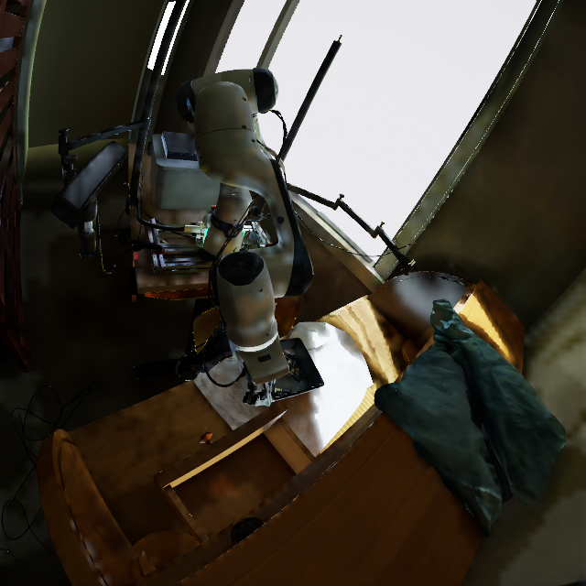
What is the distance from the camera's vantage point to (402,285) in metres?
1.144

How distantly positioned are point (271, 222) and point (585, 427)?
5.601ft

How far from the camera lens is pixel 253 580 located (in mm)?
160

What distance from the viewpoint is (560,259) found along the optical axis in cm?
74.3

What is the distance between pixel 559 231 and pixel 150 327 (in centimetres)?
204.9

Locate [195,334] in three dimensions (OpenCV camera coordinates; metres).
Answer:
(-0.295, 0.126, 0.849)

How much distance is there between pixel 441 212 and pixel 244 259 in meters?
0.950

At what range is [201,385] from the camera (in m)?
0.700

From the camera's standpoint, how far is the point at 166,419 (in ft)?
1.974

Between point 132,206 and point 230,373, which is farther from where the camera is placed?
point 132,206

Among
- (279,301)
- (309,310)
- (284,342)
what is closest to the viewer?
(284,342)

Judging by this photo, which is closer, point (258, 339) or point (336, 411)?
point (258, 339)

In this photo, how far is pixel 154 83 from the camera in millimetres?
752

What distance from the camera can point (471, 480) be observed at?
0.903ft

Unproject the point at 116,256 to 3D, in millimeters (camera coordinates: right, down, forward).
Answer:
(-1273, -261, 1844)

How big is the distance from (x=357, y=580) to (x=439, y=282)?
3.398 feet

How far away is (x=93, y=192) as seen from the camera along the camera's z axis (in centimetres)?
26.5
